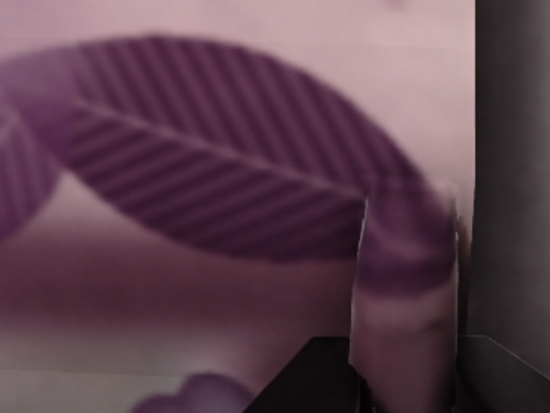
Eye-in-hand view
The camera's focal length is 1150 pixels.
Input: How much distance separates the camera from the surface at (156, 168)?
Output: 105 mm
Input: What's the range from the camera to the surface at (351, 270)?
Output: 107 mm
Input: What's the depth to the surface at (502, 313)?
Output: 141 mm
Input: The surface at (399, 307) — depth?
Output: 95 mm
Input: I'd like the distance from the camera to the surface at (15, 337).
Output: 114 mm
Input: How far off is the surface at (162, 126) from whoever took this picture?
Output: 104 mm
